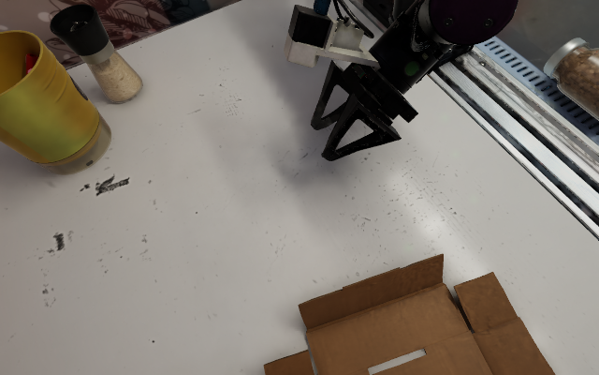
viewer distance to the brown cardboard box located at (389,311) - 35.5 cm
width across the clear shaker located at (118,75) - 5.6 cm
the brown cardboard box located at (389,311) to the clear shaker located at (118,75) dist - 49.4 cm
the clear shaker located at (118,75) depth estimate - 51.2 cm
